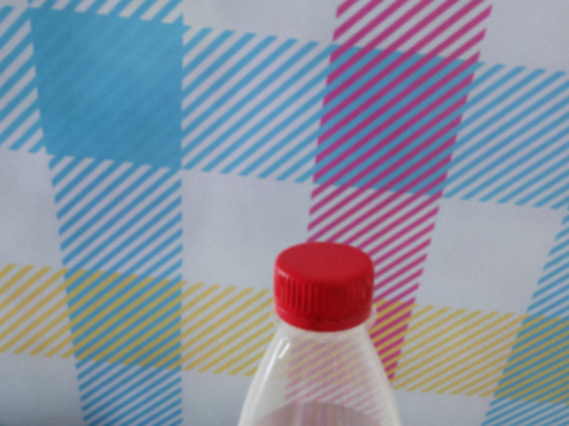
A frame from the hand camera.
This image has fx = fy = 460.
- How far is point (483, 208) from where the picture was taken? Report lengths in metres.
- Roughly 0.309 m.
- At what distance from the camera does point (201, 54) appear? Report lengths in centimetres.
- Roughly 27.6 cm.
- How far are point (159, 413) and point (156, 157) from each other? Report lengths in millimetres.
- Roughly 234 mm.
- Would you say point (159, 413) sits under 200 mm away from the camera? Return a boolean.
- False
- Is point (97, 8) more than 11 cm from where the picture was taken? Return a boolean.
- True
